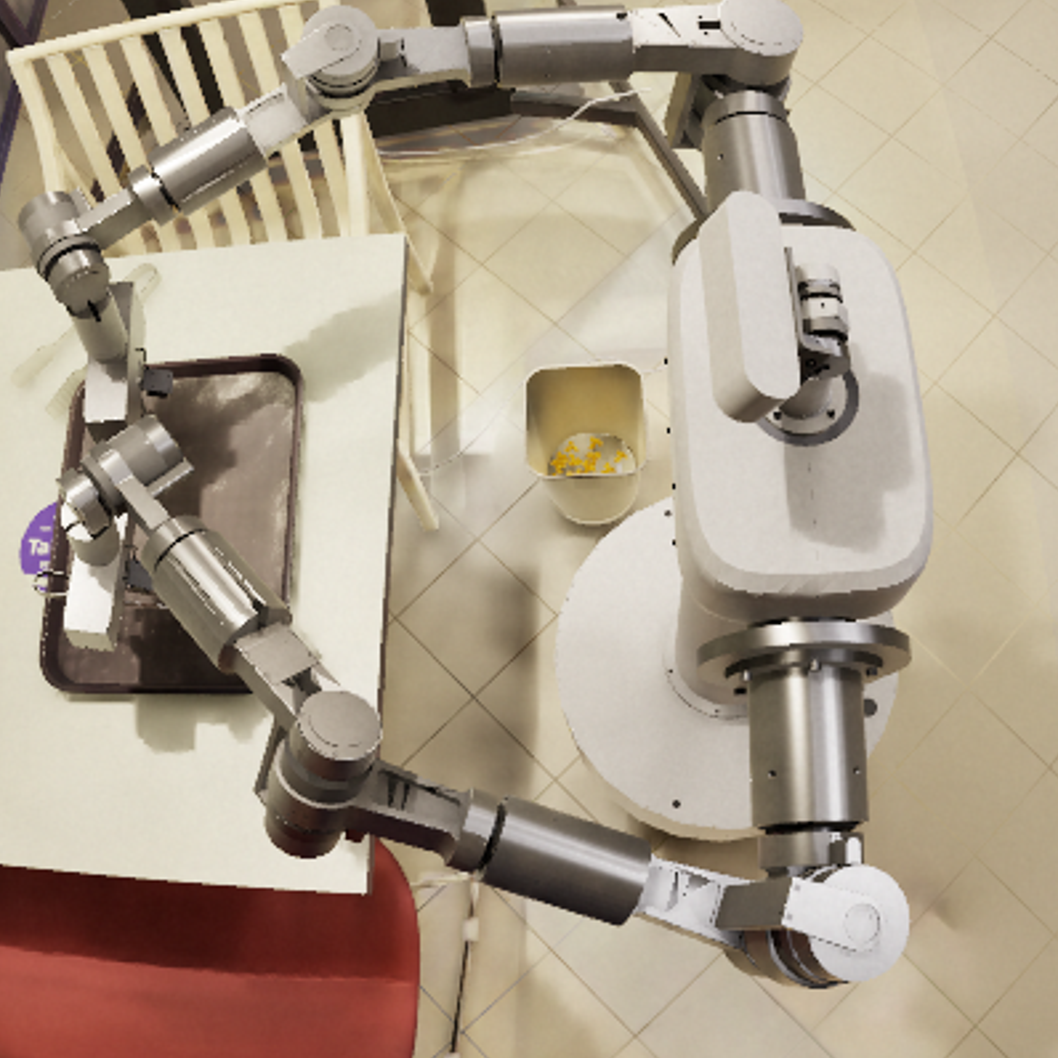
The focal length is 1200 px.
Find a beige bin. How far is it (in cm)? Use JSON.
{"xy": [618, 384], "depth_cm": 191.5}
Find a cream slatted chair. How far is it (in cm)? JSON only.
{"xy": [229, 83], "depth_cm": 169.1}
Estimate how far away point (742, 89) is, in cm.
104.5
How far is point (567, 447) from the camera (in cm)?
209.4
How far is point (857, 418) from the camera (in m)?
0.857
